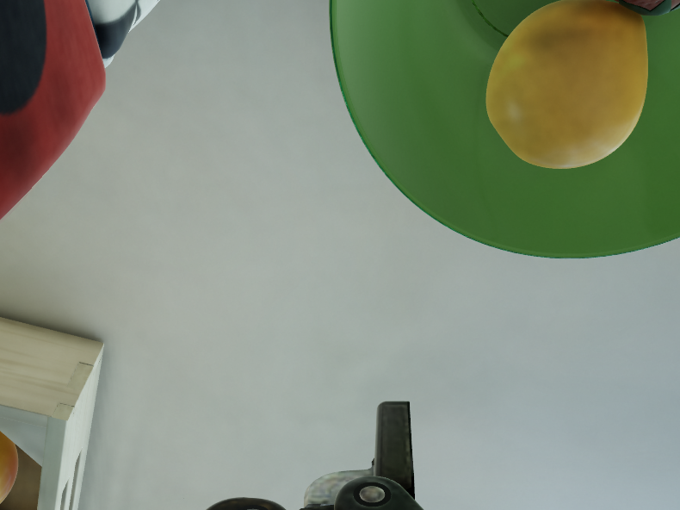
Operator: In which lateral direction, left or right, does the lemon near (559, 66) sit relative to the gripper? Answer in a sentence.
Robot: To line up with the lemon near (559, 66), the gripper must shift right.
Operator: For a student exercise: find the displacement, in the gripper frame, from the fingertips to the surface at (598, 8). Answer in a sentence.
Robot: From the current fingertip position, the surface at (598, 8) is reached by moving 1.3 inches right, 3.9 inches up and 4.5 inches forward.
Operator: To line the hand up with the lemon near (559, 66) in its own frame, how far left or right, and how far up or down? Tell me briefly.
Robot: The gripper should go 0.7 inches right and 3.2 inches up.
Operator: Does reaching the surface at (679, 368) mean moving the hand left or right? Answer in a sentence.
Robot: Compared with the jaws, the surface at (679, 368) is off to the right.
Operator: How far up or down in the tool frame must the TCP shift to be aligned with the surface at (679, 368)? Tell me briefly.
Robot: Move the gripper 2.5 inches down.
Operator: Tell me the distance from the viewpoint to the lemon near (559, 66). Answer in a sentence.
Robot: Relative to the camera, the lemon near (559, 66) sits at a depth of 9.5 inches.
